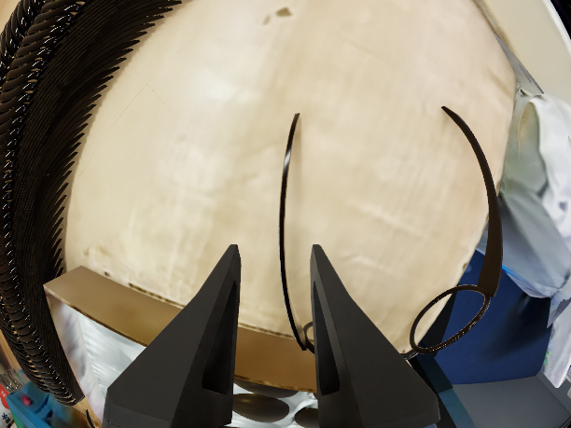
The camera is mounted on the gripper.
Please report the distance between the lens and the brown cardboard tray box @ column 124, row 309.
133 mm
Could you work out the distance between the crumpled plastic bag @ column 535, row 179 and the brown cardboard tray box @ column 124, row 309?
310 mm
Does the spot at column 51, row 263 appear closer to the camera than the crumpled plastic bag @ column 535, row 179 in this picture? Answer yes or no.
No
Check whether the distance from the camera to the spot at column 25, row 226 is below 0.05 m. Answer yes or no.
No
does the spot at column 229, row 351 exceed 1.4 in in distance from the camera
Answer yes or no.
Yes
